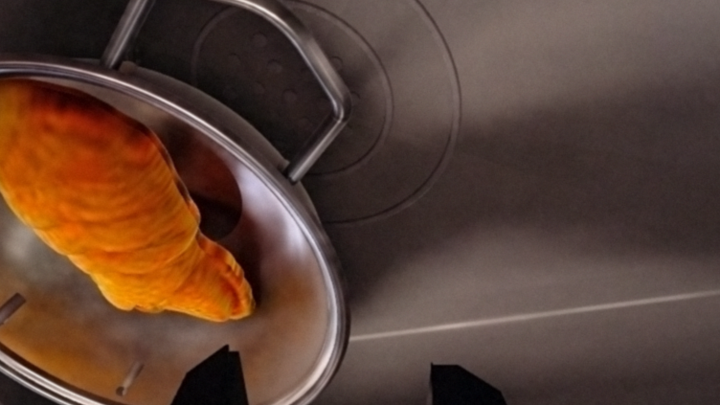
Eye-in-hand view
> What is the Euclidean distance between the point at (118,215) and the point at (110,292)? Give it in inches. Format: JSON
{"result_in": 1.2}
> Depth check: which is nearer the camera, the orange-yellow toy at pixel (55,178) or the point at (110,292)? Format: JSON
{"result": "orange-yellow toy at pixel (55,178)"}
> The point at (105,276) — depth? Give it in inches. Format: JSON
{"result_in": 6.3}
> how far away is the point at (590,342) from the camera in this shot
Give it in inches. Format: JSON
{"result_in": 6.9}
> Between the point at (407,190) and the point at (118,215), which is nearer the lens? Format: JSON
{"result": "point at (118,215)"}
